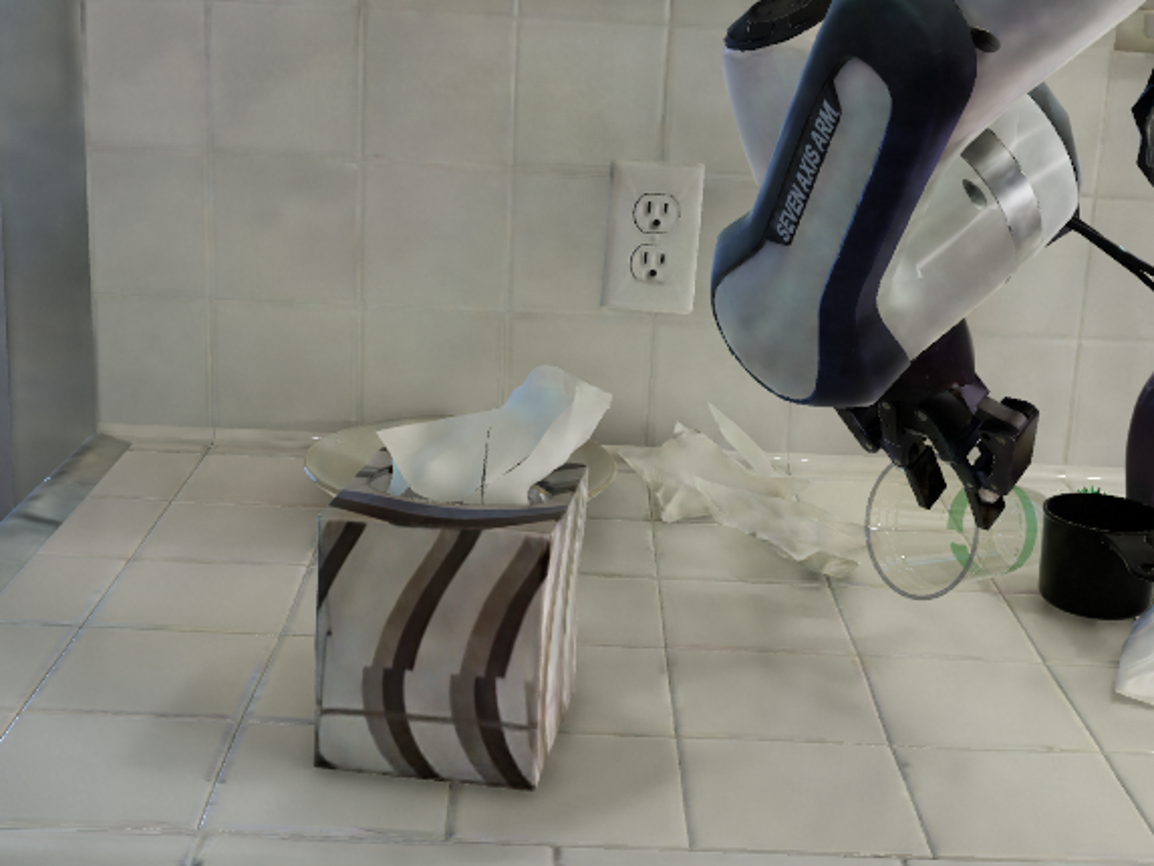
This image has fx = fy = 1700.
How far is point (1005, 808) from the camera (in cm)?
82.2
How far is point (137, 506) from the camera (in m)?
1.168
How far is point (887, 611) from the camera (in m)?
1.060
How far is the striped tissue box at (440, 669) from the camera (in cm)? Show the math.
Real span ≈ 13.7 cm
Endpoints: (433, 781), (452, 501)
Apparent span = √((452 − 433)² + (781 − 501)²) = 281 px
Depth = focal length × real span ÷ apparent span = 1700 × 13.7 ÷ 281 = 82.9 cm
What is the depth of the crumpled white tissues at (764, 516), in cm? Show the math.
Real span ≈ 11.2 cm
Endpoints: (694, 486), (844, 551)
Apparent span = √((844 − 694)² + (551 − 486)²) = 163 px
Depth = focal length × real span ÷ apparent span = 1700 × 11.2 ÷ 163 = 116.8 cm
